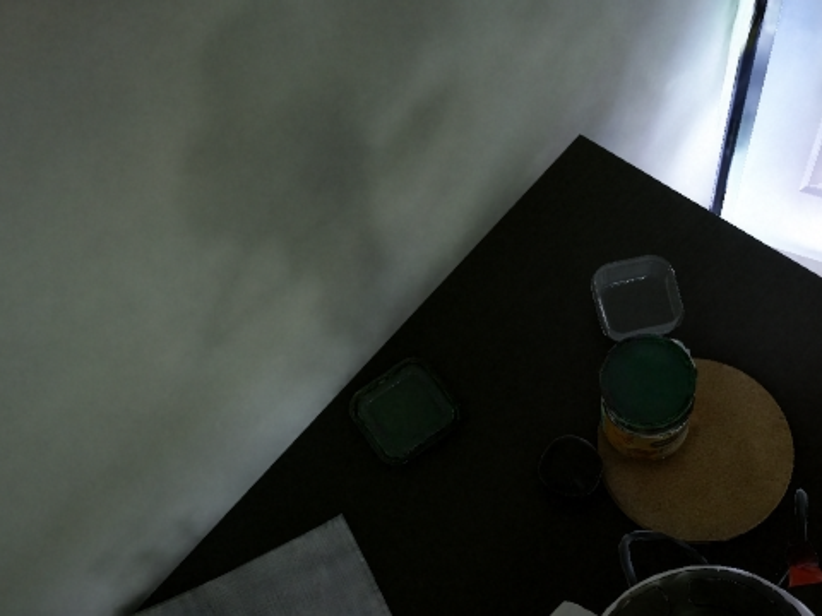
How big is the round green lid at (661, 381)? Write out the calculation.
Physical size ≈ 8.8 cm
Edges: (599, 381), (696, 381)
Apparent size = 696 - 599 = 97 px
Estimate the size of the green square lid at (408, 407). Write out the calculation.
Physical size ≈ 9.3 cm
Edges: (366, 437), (444, 383)
Apparent size = √((444 - 366)² + (437 - 383)²) = 95 px
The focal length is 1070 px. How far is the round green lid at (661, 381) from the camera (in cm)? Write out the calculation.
Distance = focal length × physical size / apparent size = 1070 × 8.8 / 97 = 97.1 cm
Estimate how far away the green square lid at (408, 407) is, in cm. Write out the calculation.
Distance = focal length × physical size / apparent size = 1070 × 9.3 / 95 = 104.7 cm
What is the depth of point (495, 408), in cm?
105.5
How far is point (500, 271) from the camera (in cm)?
112.9
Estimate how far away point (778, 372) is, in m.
1.054
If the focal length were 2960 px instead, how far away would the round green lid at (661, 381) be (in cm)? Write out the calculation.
Distance = focal length × physical size / apparent size = 2960 × 8.8 / 97 = 268.5 cm
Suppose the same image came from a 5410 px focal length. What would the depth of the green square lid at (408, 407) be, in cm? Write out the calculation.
Distance = focal length × physical size / apparent size = 5410 × 9.3 / 95 = 529.6 cm
